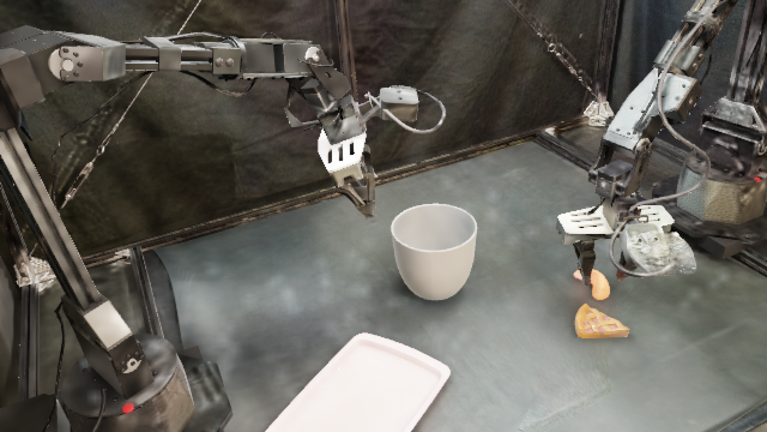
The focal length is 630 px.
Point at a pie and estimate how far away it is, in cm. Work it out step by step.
Position in the image: (593, 328)
Endpoints: (575, 321), (618, 321)
Size in pixels = 618 − 575 = 43 px
Physical size ≈ 5.9 cm
Depth = focal length × physical size ÷ size in pixels = 630 × 5.9 ÷ 43 = 86.4 cm
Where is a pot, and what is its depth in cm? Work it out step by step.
Position in the image: (438, 239)
Endpoints: (433, 204), (433, 299)
Size in pixels = 299 − 204 = 95 px
Physical size ≈ 14.7 cm
Depth = focal length × physical size ÷ size in pixels = 630 × 14.7 ÷ 95 = 97.5 cm
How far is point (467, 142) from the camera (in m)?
1.358
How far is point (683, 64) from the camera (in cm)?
78.7
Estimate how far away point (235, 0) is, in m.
1.003
